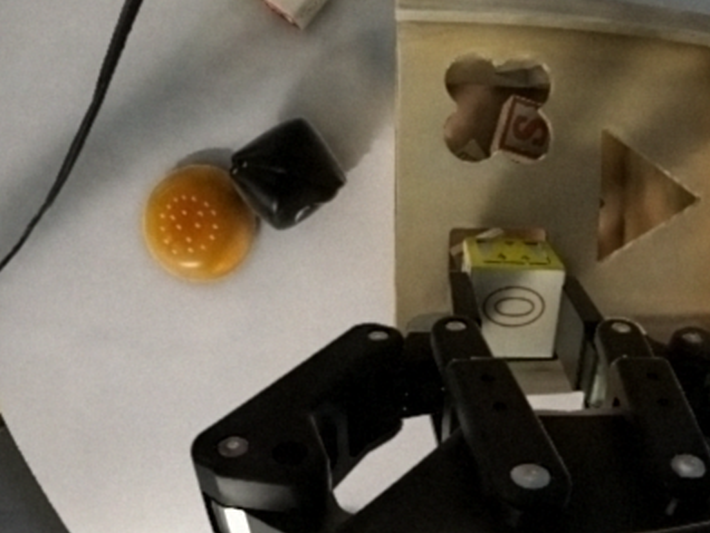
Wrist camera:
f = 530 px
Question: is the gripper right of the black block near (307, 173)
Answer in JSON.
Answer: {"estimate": true}

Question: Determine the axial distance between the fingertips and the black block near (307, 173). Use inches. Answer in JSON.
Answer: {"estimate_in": 4.0}

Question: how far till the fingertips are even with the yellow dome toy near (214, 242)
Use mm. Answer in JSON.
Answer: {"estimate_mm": 122}

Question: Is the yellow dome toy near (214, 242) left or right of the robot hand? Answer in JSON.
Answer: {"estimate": "left"}

